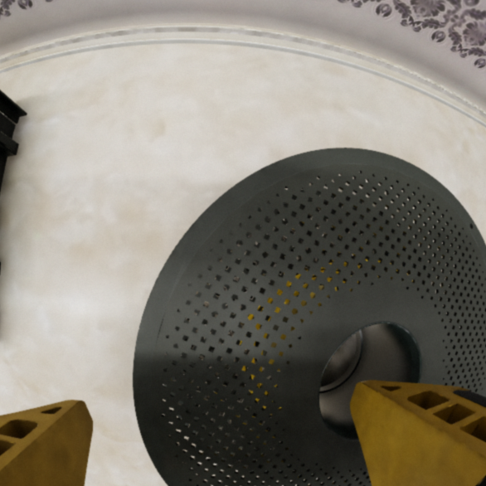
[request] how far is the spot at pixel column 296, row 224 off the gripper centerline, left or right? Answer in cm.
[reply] right 2.7
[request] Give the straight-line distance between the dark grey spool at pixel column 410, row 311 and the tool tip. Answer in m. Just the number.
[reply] 0.087
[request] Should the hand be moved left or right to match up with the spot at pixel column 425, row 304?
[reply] right
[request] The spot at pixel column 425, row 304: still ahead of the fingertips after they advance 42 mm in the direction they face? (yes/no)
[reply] no
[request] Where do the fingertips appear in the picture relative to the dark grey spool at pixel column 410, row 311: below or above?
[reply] below
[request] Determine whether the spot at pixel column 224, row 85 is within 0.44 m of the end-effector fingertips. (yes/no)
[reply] yes
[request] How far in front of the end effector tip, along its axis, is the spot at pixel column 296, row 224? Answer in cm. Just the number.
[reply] 3.3
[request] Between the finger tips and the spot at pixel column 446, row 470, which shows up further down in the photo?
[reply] the spot at pixel column 446, row 470
